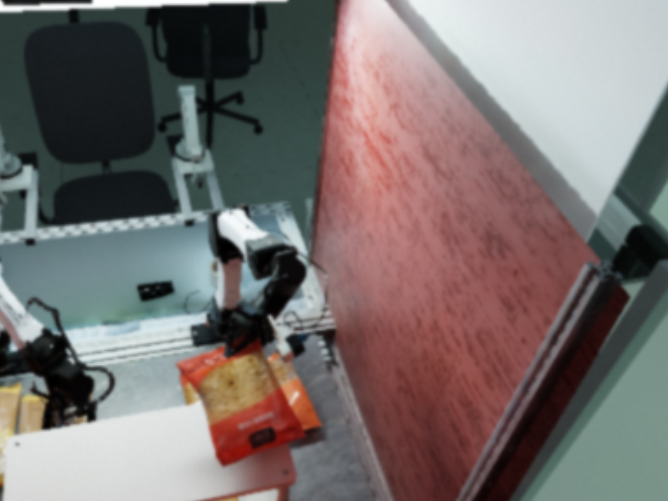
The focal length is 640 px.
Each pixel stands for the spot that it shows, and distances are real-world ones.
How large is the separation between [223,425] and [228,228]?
1.551ft

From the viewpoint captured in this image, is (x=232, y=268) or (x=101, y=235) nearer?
(x=232, y=268)

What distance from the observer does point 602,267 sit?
725mm

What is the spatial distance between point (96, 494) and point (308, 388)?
71.8 centimetres

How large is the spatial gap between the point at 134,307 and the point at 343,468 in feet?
2.52

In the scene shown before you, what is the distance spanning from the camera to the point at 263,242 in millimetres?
1283

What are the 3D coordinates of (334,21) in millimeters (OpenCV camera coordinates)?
(-1, -532, 1524)

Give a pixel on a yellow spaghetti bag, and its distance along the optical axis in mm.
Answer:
[6, 411], 1501 mm

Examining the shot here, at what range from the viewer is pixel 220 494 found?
1.07m

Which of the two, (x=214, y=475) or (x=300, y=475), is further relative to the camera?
(x=300, y=475)

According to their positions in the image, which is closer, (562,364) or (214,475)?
(562,364)

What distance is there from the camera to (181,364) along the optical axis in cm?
114.9

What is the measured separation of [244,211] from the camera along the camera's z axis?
4.806ft

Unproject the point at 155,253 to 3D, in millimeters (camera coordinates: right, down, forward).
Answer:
(-569, 10, 1991)

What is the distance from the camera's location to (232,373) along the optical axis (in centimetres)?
114.6

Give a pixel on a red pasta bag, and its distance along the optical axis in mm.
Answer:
(240, 385), 1134 mm

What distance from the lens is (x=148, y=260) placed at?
196.5cm

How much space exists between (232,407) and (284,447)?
0.13m

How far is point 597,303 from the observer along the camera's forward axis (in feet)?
2.45
